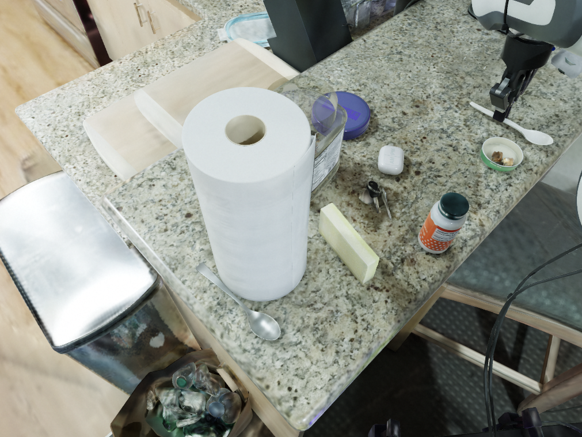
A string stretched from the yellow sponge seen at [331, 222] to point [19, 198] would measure 92 centimetres.
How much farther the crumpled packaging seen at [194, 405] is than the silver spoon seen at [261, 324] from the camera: 52 centimetres.
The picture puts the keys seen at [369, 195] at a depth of 72 centimetres.
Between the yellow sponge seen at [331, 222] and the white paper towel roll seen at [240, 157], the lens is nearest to the white paper towel roll.
